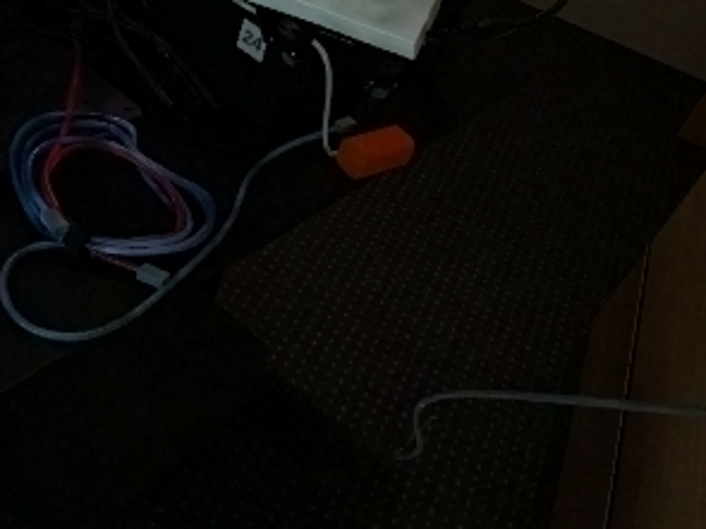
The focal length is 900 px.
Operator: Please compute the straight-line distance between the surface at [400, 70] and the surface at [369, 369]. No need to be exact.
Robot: 1.1 meters
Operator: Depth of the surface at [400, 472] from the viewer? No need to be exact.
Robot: 1.5 meters
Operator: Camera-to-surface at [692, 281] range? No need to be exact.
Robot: 1.4 meters
